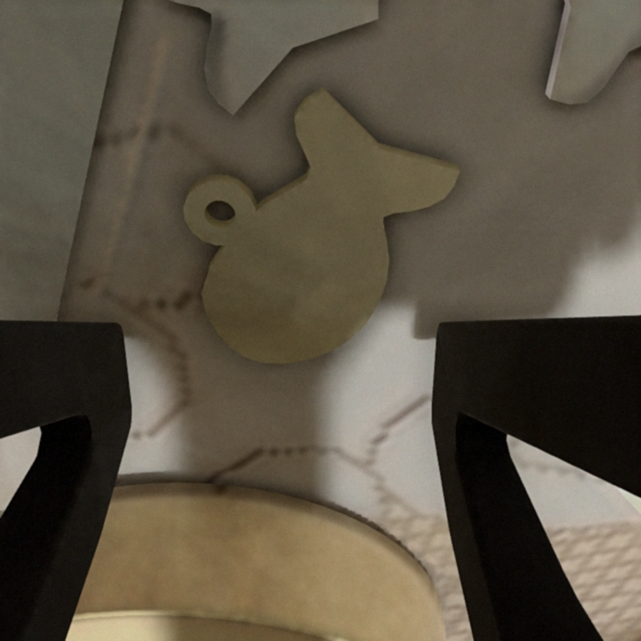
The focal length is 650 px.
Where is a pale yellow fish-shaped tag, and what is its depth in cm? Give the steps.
Position in the image: (295, 291)
Edges: (214, 174), (385, 283)
Apparent size = √((385 - 214)² + (283 - 174)²) = 203 px
Physical size ≈ 2.7 cm
Distance from the camera = focal length · physical size / apparent size = 650 · 2.7 / 203 = 8.6 cm
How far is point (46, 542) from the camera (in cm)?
6.4
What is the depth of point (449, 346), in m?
0.075
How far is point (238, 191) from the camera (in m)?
0.081
